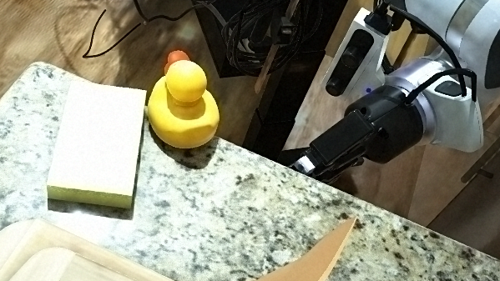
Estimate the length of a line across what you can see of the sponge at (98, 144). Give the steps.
True size ≈ 7.0 cm
Edge pixels: (56, 139), (139, 149)
Size in pixels = √((139 - 56)² + (149 - 139)²) = 84 px
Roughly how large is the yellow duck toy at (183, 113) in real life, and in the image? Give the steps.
True size ≈ 7.6 cm
Edge pixels: (165, 66), (196, 146)
Size in pixels = √((196 - 165)² + (146 - 66)²) = 86 px
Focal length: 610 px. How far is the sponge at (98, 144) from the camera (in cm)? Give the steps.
Distance = focal length × true size / size in pixels = 610 × 7.0 / 84 = 50.8 cm
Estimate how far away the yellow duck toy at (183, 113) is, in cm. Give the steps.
Distance = focal length × true size / size in pixels = 610 × 7.6 / 86 = 53.9 cm
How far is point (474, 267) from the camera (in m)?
0.525
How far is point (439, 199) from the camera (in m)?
1.261
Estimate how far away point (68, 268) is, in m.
0.439
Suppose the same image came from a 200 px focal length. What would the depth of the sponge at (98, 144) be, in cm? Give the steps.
Distance = focal length × true size / size in pixels = 200 × 7.0 / 84 = 16.7 cm
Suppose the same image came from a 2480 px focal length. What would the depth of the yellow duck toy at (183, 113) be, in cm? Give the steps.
Distance = focal length × true size / size in pixels = 2480 × 7.6 / 86 = 219.2 cm
